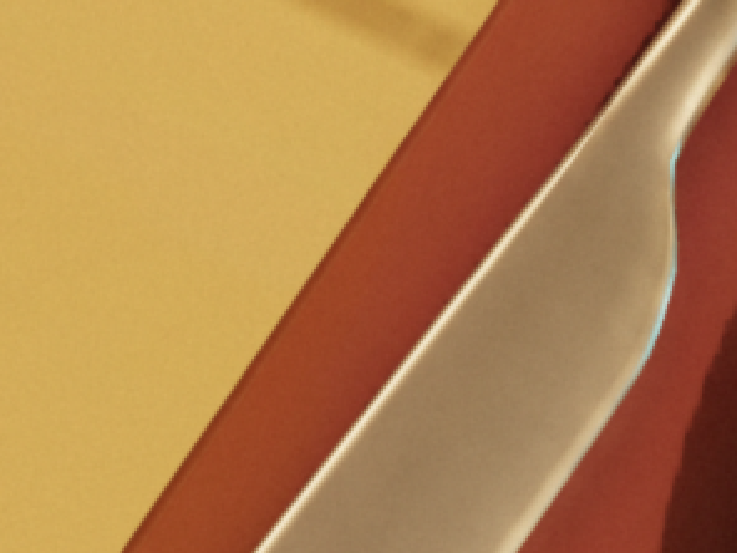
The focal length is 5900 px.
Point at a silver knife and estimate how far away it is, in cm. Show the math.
Location: (456, 467)
Edge pixels: (355, 421), (517, 548)
Size in the image = √((517 - 355)² + (548 - 421)²) = 206 px
Actual size ≈ 2.0 cm
Depth = focal length · actual size / size in the image = 5900 · 2.0 / 206 = 57.3 cm
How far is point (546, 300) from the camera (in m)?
0.556
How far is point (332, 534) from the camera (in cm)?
54.5
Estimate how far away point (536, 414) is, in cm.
55.1
